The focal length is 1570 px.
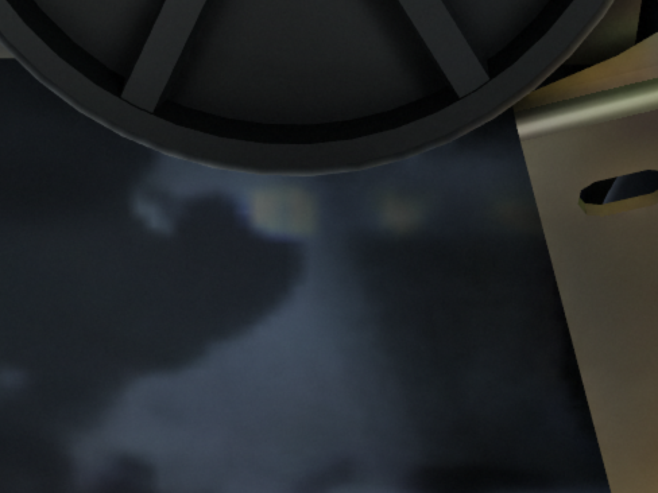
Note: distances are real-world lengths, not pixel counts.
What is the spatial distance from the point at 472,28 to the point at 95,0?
0.025m

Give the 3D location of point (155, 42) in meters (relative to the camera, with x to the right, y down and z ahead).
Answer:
(-0.011, -0.013, 0.103)

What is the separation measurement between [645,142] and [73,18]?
1.64 inches

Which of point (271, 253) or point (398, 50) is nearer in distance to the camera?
point (398, 50)

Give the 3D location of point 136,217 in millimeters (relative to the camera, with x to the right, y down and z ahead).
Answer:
(-18, -3, 147)

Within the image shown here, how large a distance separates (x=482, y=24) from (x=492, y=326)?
0.053m

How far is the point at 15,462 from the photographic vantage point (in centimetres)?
16.3

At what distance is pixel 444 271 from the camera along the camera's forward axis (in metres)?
0.149

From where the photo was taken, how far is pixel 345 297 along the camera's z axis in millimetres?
151

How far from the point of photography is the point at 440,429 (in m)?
0.160

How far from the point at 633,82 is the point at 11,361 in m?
0.072

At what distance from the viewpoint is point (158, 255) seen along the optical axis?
0.149m

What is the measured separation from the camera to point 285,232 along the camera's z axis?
0.147m

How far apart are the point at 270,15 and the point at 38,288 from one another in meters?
0.055

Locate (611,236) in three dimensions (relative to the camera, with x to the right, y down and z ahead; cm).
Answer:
(2.2, -0.1, 12.0)

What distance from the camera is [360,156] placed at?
0.105m

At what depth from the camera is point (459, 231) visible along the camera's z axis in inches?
5.78

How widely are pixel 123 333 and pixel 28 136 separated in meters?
0.023

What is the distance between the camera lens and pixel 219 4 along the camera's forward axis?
0.106 meters
